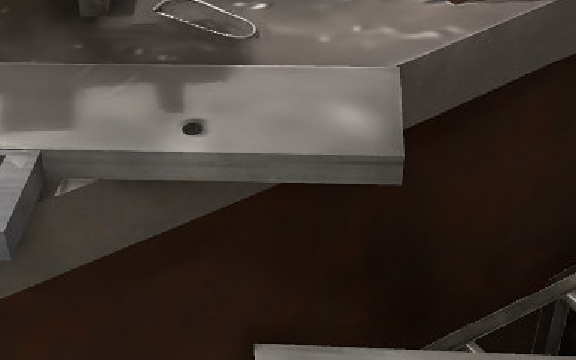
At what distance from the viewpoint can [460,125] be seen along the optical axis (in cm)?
53.5

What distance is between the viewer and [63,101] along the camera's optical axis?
0.412 m

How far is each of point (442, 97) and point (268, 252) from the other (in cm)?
12.2

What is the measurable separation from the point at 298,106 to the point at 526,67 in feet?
0.585

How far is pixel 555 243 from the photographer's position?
666 millimetres

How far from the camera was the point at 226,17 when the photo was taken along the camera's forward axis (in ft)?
1.647

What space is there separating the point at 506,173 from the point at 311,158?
238 mm

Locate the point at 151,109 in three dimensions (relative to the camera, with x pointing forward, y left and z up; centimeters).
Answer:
(40.7, 5.9, 3.1)

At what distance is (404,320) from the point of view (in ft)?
2.003

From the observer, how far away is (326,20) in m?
0.498

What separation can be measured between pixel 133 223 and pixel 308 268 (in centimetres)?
13.9

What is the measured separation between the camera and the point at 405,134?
51.2 cm

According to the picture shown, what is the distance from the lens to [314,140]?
388 mm

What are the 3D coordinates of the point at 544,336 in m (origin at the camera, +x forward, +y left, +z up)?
(0.634, -0.168, -0.103)

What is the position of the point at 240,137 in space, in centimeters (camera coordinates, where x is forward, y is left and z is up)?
(39.0, 2.0, 1.8)

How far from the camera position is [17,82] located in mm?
425
